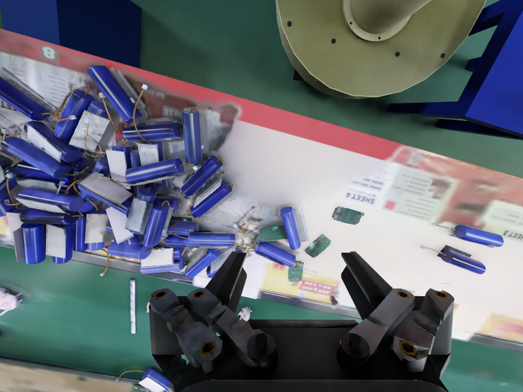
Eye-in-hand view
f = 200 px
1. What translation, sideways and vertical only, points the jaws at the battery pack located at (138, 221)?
Left 19.7 centimetres / up 0.7 centimetres
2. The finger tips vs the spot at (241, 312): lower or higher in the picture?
Higher
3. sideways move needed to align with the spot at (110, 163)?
Left 23.0 centimetres
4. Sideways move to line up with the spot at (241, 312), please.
Left 8.4 centimetres
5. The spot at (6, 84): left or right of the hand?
Left
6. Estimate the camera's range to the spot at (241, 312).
36.8 centimetres
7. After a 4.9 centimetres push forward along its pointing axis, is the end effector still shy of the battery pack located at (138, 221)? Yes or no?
Yes
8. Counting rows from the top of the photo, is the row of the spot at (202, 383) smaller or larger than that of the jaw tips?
Larger
